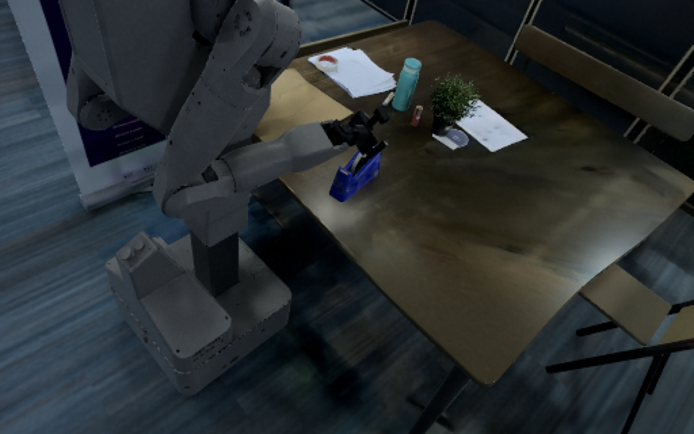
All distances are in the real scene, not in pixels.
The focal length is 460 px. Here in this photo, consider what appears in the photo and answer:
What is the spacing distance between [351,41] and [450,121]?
748 millimetres

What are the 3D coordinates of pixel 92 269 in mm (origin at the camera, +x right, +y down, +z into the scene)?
(-1088, 223, 1991)

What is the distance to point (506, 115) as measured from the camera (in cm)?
196.3

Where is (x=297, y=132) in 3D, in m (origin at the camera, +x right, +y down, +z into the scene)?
(-0.126, -0.216, 1.184)

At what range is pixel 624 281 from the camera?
1840 mm

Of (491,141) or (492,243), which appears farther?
(491,141)

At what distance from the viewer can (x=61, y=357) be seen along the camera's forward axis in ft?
5.69

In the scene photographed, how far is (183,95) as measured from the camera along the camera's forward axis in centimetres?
99.7

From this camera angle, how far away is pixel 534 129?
1932 millimetres

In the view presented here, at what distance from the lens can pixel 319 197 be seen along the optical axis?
146.9 cm

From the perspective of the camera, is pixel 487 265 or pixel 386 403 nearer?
pixel 487 265

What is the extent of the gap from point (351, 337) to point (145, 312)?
34.51 inches

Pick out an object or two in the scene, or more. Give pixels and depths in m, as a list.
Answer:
- teal bottle (412, 76): 1.738 m
- potted green plant (447, 106): 1.646 m
- blue tape dispenser (338, 190): 1.453 m

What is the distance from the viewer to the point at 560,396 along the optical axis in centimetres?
197.4

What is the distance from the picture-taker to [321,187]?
58.98 inches

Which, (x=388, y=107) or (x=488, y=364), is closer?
(x=488, y=364)

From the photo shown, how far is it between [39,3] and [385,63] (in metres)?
1.31

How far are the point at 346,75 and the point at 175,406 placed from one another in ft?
4.74
